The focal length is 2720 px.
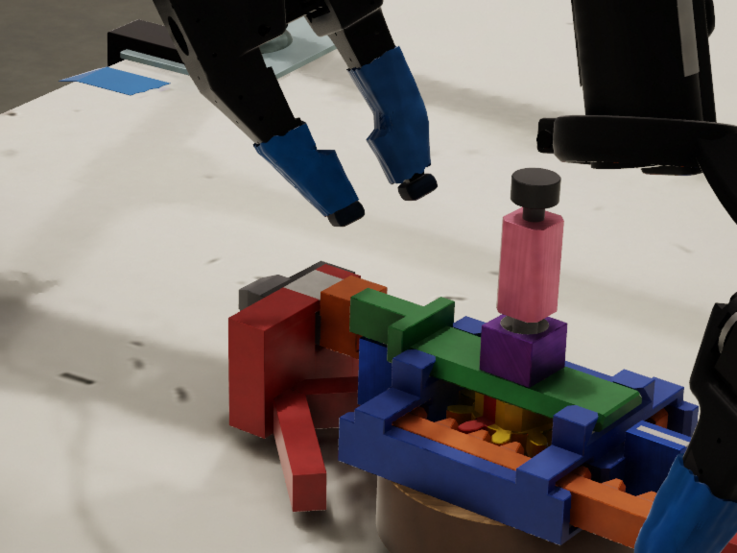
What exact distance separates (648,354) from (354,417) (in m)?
0.186

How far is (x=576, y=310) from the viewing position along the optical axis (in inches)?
41.43

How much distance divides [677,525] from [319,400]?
0.851 feet

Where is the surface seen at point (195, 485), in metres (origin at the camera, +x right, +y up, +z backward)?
(-0.058, -0.070, -0.917)

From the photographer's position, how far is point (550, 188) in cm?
84.2

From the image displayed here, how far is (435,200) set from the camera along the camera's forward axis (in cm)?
114.8

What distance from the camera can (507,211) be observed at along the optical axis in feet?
3.737

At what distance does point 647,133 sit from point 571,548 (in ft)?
0.598

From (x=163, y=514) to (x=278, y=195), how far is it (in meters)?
0.275

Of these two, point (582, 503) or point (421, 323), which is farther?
point (421, 323)

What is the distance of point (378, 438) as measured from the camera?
0.866 meters

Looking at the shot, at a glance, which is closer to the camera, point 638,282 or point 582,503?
point 582,503

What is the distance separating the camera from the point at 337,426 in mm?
944

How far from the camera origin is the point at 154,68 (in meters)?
1.283

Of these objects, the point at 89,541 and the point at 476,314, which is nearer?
the point at 89,541

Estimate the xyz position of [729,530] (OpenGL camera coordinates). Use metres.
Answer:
(0.093, -0.066, -0.702)

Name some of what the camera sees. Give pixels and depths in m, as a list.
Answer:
- bushing [530,363]: 0.859 m
- green bar [400,318]: 0.893 m

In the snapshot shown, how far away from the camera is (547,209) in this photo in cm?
114.2
